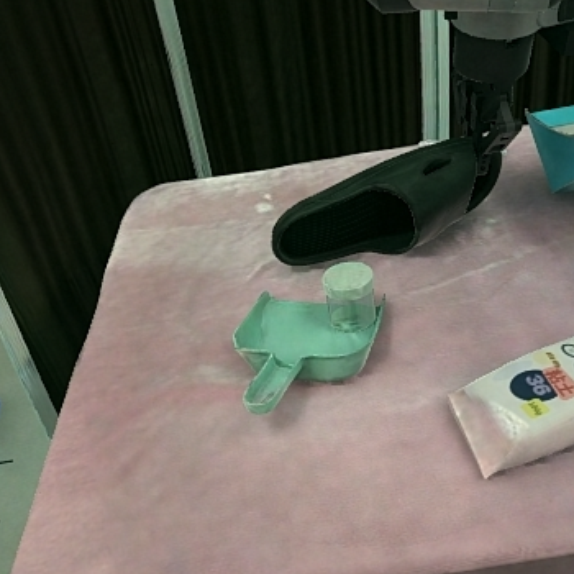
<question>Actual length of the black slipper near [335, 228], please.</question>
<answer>Approximately 10.9in</answer>
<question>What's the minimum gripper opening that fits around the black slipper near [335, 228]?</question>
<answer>Approximately 3.9in</answer>
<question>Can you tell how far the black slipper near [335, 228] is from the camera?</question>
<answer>Approximately 30.8in</answer>
